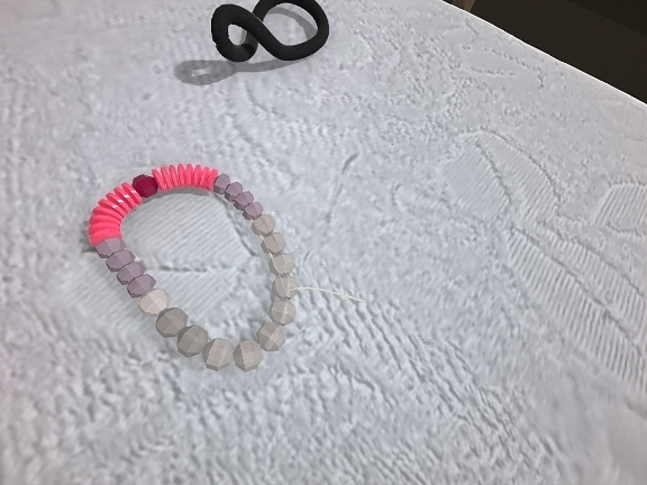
The spot at pixel [511, 381] sits 8 centimeters from the camera.
In camera coordinates, the black hair tie @ [219, 17] has a depth of 9 centimeters.
In terms of distance to the camera, between the spot at pixel [444, 12] and the spot at pixel [515, 463] the larger belongs to the spot at pixel [444, 12].
The distance between the lens and the spot at pixel [358, 401] is 7 centimeters.
